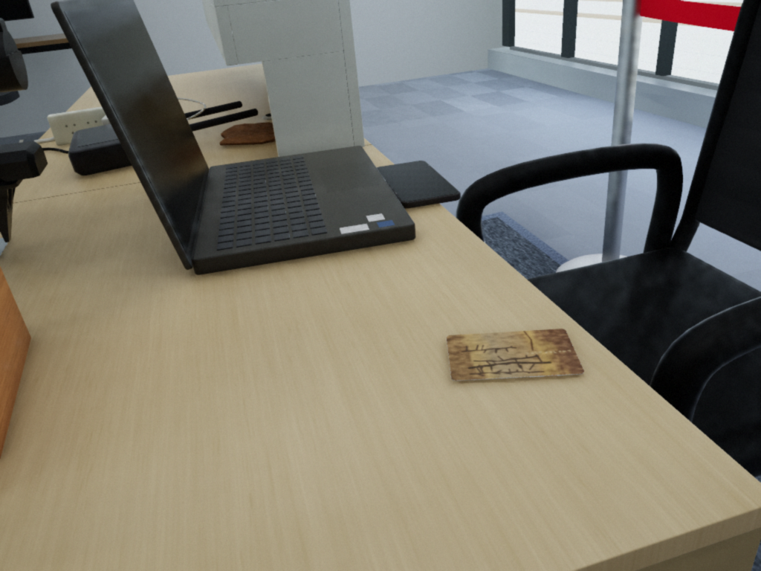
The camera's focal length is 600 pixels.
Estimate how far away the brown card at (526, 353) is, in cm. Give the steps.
True size ≈ 8.5 cm
Edges: (448, 358), (575, 351)
Apparent size = √((575 − 448)² + (358 − 351)²) = 127 px
Distance from the camera = focal length × true size / apparent size = 600 × 8.5 / 127 = 40.2 cm
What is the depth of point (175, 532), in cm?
30.3
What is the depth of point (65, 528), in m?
0.31
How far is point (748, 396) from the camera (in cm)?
70.3
